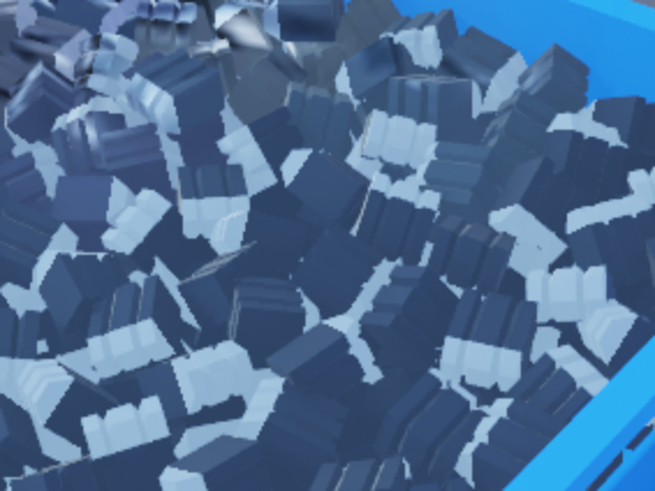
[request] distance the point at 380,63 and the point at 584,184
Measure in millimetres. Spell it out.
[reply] seventy-seven millimetres
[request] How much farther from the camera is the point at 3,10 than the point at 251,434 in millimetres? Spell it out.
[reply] one hundred fifty-four millimetres
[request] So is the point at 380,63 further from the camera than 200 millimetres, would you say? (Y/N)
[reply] Y
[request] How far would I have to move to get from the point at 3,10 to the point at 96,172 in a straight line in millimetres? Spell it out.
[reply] ninety millimetres
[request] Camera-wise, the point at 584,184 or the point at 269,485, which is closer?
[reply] the point at 269,485
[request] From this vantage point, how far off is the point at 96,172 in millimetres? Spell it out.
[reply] four hundred twenty-eight millimetres
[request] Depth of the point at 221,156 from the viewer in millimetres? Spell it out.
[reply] four hundred thirty millimetres
